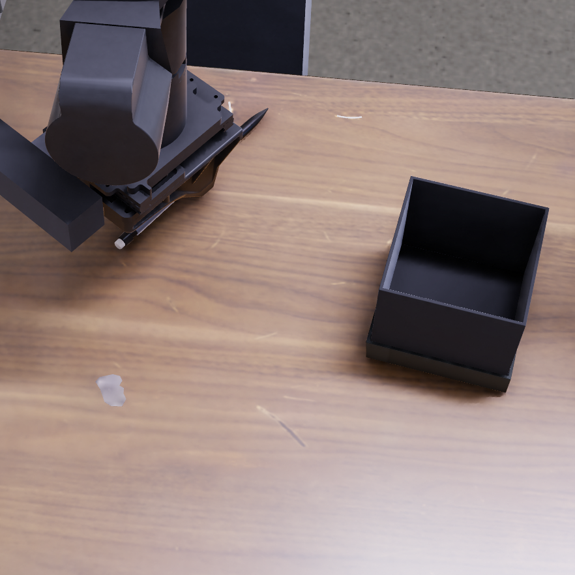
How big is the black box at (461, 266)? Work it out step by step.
Physical span ≈ 11.3 cm
Opposite edges: (435, 374), (480, 191)
Apparent span = √((480 - 435)² + (374 - 191)²) = 188 px
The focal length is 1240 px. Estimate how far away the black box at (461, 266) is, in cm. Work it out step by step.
Distance = focal length × physical span / apparent span = 1240 × 11.3 / 188 = 74.5 cm
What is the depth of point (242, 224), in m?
0.816
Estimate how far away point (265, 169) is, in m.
0.841
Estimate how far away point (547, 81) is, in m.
2.024
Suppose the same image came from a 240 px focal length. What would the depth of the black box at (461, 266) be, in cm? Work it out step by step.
Distance = focal length × physical span / apparent span = 240 × 11.3 / 188 = 14.4 cm
